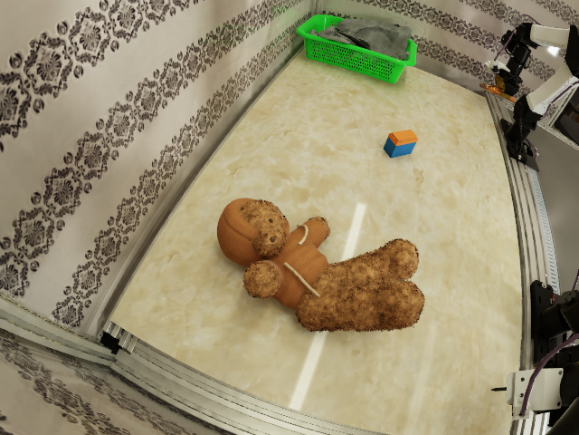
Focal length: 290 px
Prompt: Measure how far the green plastic basket located at x=316, y=22 and the spot at pixel x=184, y=246 are from each other.
Response: 0.865 metres

Prompt: Which of these two is further from the camera: the green plastic basket located at x=316, y=22, the brown plush toy located at x=369, y=294?
Response: the green plastic basket

Prompt: Tell me how much more distant the grey garment located at x=393, y=35 is than the spot at pixel x=184, y=246.
Response: 0.373 metres

Prompt: how far past the spot at pixel x=90, y=218 is the spot at pixel x=269, y=317, depth-wise
Response: 0.088 metres

Prompt: Roughly how far is the brown plush toy located at x=369, y=294 from the grey garment located at x=393, y=35 in the actual scene?
Response: 0.923 metres

Prompt: Estimate how far from the lens the spot at pixel x=33, y=52 is.
Response: 0.168 metres

Prompt: From where this photo was taken, how far away is the spot at pixel x=110, y=125?
Response: 0.315 metres

